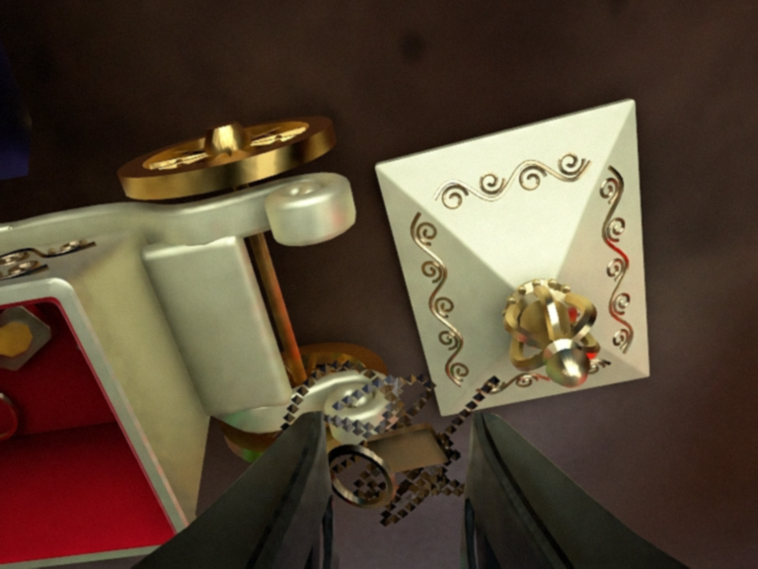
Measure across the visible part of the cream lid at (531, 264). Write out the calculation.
Actual size: about 7.5 cm
Endpoints: (409, 296), (642, 236)
Size in pixels = sqrt((642 - 409)^2 + (296 - 236)^2) = 241 px
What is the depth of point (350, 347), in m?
0.19
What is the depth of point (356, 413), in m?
0.14
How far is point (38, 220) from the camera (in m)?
0.14
